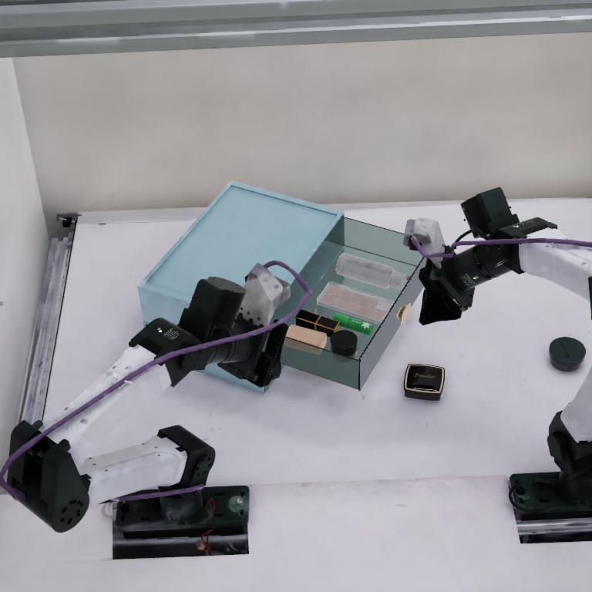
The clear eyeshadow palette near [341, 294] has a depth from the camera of 1.97 metres.
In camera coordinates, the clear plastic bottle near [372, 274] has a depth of 1.98 metres.
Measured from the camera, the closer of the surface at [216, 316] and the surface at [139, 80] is the surface at [216, 316].
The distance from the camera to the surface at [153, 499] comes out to 1.73 metres.
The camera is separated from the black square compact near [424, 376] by 1.92 metres.
